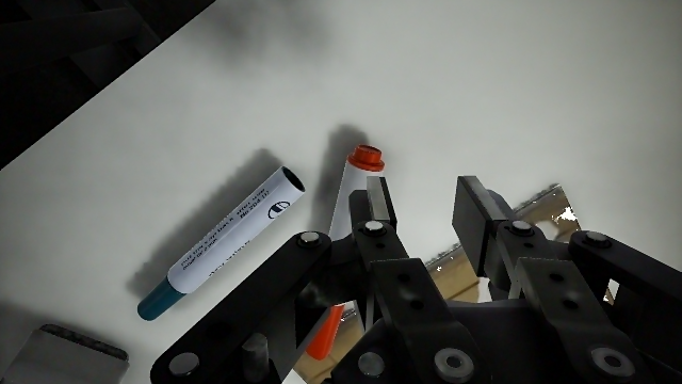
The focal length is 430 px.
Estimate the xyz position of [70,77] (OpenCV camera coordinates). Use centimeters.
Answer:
(-55.4, -23.5, 88.0)

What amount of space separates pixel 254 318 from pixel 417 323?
0.111 feet

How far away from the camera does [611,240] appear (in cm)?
12.0

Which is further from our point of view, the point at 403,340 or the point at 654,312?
the point at 654,312

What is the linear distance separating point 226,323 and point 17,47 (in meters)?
0.502

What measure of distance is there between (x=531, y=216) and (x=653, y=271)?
161 mm

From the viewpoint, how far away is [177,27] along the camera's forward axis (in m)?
0.864

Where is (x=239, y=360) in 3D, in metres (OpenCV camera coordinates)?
(-0.020, 0.033, 0.084)

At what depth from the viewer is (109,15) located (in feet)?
2.176

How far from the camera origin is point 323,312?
0.402 ft

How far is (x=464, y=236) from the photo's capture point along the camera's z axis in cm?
15.7

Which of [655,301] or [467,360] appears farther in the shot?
[655,301]

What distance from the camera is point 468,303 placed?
0.326 ft

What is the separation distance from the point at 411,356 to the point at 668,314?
69mm

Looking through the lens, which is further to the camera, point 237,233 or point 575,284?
point 237,233

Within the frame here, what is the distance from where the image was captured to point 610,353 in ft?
0.236

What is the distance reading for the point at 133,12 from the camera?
2.473 feet

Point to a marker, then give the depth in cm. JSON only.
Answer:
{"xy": [232, 239], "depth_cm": 22.8}
